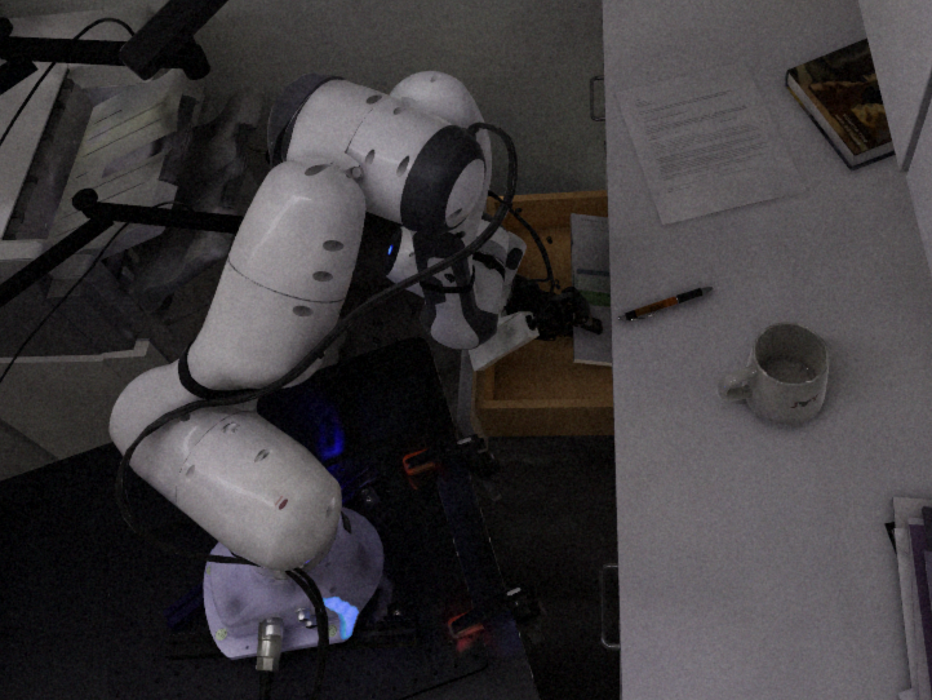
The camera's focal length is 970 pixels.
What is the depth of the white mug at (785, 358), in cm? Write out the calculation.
Actual size ≈ 13.2 cm
Edges: (759, 415), (802, 324)
Size in the image = sqrt((802 - 759)^2 + (415 - 324)^2) = 101 px
Distance = focal length * actual size / size in the image = 970 * 13.2 / 101 = 126.8 cm
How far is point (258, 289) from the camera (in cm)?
81.9
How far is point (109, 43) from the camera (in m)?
1.051
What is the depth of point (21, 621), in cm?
126.8
